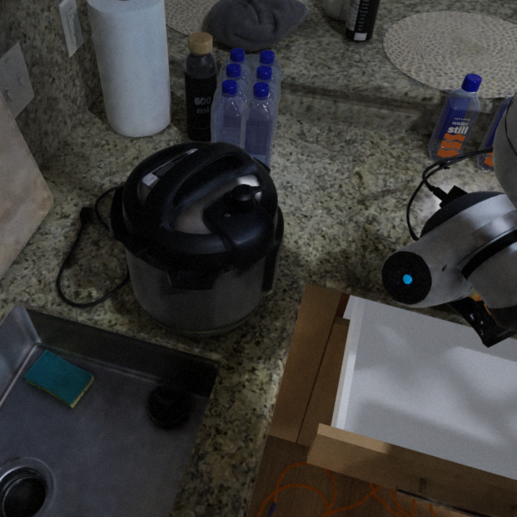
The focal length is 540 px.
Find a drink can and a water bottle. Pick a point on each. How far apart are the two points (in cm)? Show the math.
Drink can: at (367, 9), depth ≈ 119.6 cm
Water bottle: at (451, 134), depth ≈ 110.1 cm
Gap across the image ≈ 33.4 cm
Depth gap = 119.6 - 110.1 = 9.5 cm
Distance = √(gap across the image² + depth gap²) = √(33.4² + 9.5²) = 34.7 cm
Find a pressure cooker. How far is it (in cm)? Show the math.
Location: (183, 216)
Edge pixels: (122, 202), (277, 208)
Size in the image = √((277 - 122)² + (208 - 202)²) = 155 px
Real size ≈ 21.8 cm
Distance from the camera = focal length · real size / size in the image = 540 · 21.8 / 155 = 75.9 cm
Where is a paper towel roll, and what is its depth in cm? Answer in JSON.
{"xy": [132, 5], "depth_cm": 104.1}
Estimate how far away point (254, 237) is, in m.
0.71
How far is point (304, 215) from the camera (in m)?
1.07
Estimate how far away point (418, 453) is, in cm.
78.8
